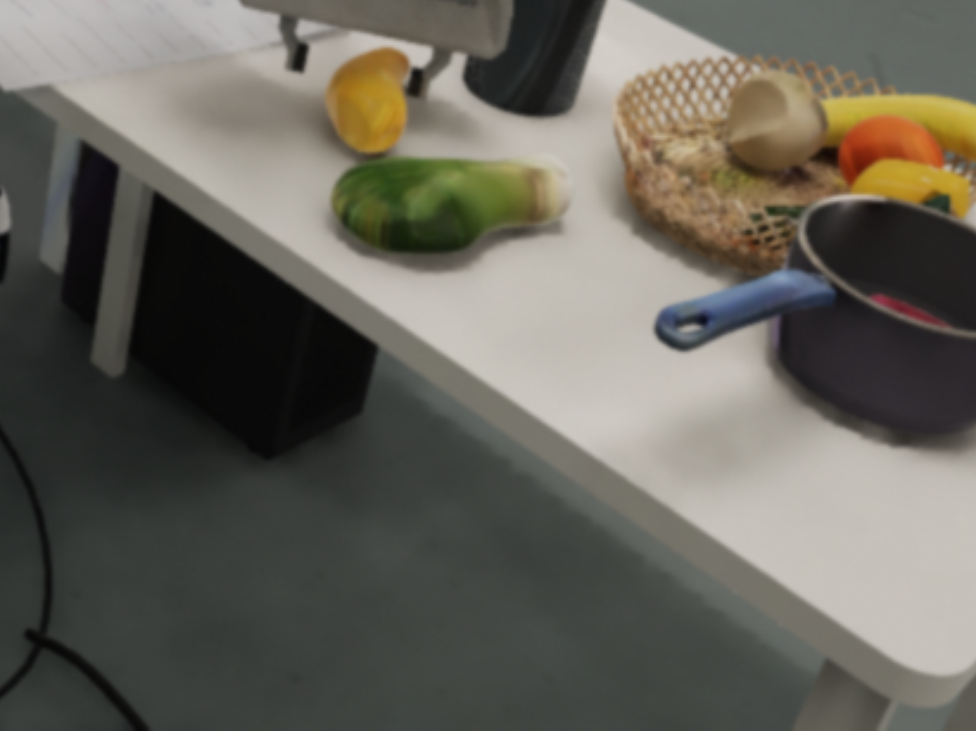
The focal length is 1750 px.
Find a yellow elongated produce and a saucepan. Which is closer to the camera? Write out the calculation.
Yellow elongated produce: at (362, 103), depth ~ 125.3 cm
Saucepan: at (860, 361), depth ~ 107.7 cm
Compare the depths: 107.7 < 125.3
Closer: saucepan
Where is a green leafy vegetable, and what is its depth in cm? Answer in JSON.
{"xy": [409, 186], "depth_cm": 117.5}
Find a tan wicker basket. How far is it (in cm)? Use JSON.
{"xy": [682, 167], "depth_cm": 135.1}
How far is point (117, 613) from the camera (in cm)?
188.8
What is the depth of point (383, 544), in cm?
206.4
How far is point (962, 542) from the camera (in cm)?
102.4
